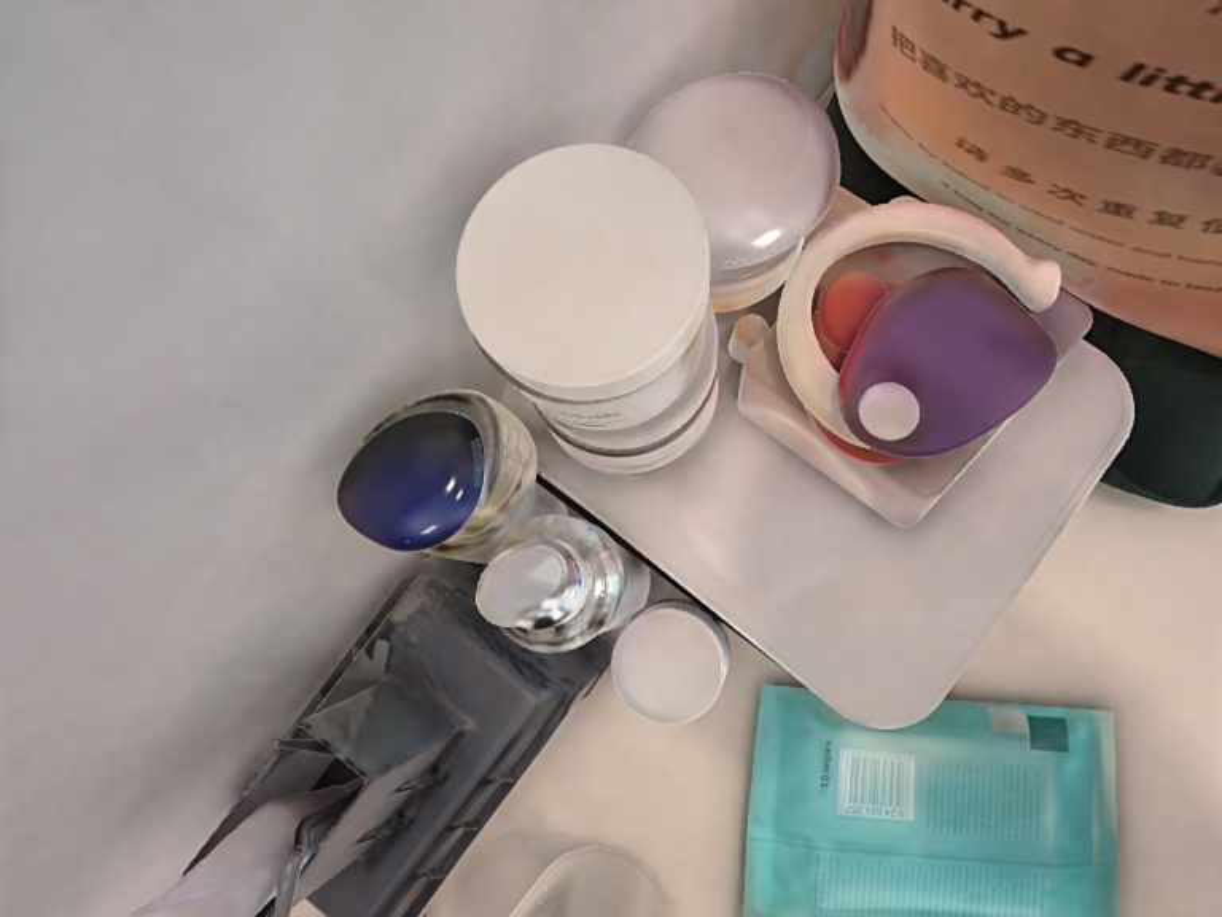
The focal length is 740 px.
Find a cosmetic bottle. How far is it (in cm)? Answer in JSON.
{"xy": [541, 564], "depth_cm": 21.7}
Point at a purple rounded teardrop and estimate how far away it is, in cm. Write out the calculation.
Location: (925, 344)
Endpoints: (776, 324), (1051, 335)
Size in the image = √((1051 - 776)² + (335 - 324)²) = 275 px
True size ≈ 8.2 cm
Depth = focal length × true size / size in the image = 740 × 8.2 / 275 = 22.1 cm
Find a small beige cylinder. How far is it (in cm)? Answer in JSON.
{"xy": [740, 335], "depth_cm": 25.5}
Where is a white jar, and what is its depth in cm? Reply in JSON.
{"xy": [587, 416], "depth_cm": 19.9}
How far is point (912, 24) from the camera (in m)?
0.22
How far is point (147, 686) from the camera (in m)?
0.23
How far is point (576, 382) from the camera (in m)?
0.17
